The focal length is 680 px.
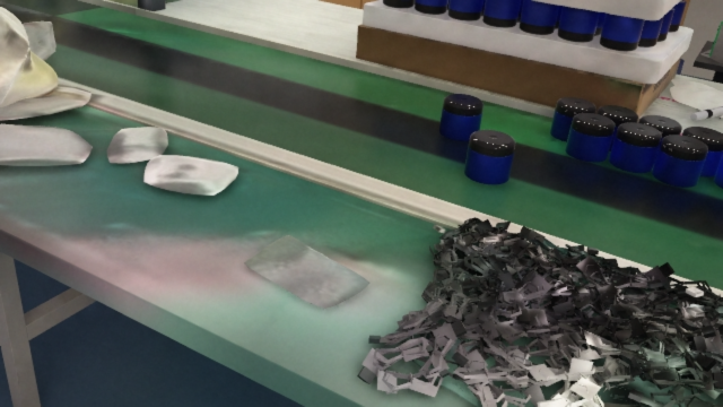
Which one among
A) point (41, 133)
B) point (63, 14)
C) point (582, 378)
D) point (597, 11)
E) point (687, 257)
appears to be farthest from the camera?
point (63, 14)

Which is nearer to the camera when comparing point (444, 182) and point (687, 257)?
point (687, 257)

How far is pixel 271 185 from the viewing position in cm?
80.8

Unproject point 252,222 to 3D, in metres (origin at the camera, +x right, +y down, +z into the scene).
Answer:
(-0.116, 0.020, 0.729)

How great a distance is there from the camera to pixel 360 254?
68.7 centimetres

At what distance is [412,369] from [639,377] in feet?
0.588

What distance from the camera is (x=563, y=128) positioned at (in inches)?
40.25

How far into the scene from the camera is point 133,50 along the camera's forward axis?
1274 millimetres

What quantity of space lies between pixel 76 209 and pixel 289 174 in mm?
247

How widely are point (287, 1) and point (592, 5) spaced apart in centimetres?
85.8

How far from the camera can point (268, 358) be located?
0.539m

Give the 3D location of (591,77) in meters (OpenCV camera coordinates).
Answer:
(0.362, -0.198, 1.077)

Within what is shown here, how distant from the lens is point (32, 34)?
43.36 inches

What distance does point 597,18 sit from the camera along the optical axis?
1.092 metres

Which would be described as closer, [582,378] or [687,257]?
[582,378]

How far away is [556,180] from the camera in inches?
35.53

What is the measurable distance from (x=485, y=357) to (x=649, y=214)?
1.316 feet
